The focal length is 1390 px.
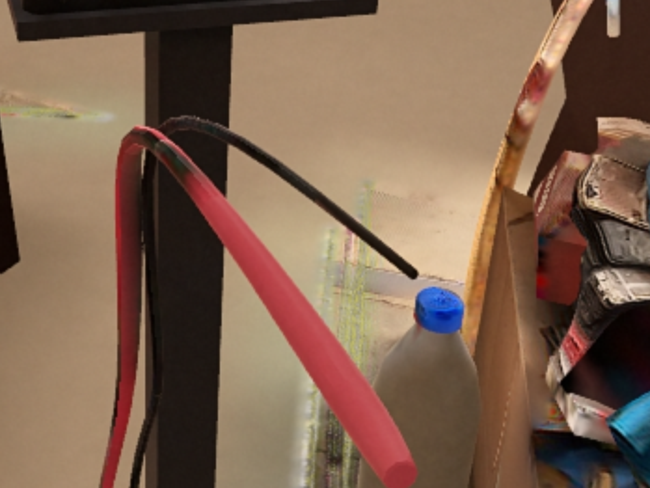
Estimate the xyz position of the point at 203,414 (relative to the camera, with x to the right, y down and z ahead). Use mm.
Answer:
(-87, 123, 1009)

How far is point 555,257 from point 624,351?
131 millimetres

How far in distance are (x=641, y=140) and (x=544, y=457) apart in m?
0.312

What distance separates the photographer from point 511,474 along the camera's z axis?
40.07 inches

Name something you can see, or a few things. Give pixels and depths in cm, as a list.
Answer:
- red cardboard box (552, 215): 105.0 cm
- red wire (375, 436): 20.6 cm
- black wire (149, 272): 38.3 cm

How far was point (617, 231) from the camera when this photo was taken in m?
1.017

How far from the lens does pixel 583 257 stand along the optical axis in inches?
40.11

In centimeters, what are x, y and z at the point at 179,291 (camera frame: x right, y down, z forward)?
(-9.7, 3.2, 93.4)

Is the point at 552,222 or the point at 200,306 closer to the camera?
the point at 200,306

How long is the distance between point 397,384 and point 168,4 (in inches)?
12.58

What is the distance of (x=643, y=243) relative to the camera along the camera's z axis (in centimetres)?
100.6

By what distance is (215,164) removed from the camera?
0.880m

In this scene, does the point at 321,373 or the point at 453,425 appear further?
the point at 453,425

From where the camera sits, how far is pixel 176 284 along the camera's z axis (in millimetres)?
929

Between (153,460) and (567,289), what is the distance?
0.336 metres

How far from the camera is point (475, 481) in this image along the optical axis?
121.7 centimetres

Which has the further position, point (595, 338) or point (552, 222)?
point (552, 222)

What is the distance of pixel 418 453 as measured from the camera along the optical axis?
0.970 m
